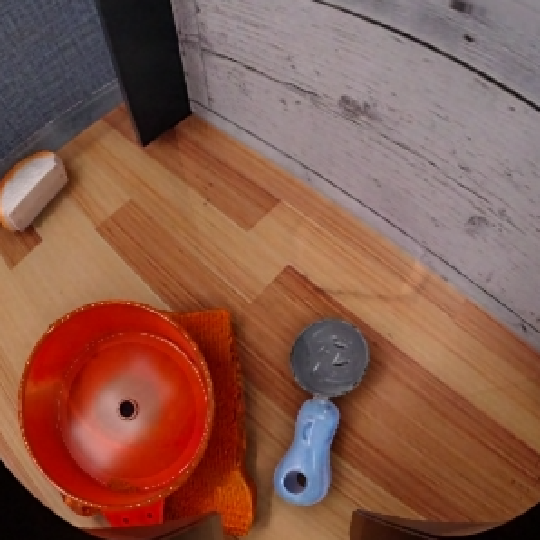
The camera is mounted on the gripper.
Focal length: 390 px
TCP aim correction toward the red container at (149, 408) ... 6.2 cm left, 0.0 cm up
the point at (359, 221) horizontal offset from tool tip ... 4.5 cm right
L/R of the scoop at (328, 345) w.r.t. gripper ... right
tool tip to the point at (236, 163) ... 20.6 cm
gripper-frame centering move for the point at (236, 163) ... 3.0 cm left, 11.2 cm up
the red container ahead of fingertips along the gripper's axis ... 6.4 cm
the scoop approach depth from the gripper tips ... 9.0 cm
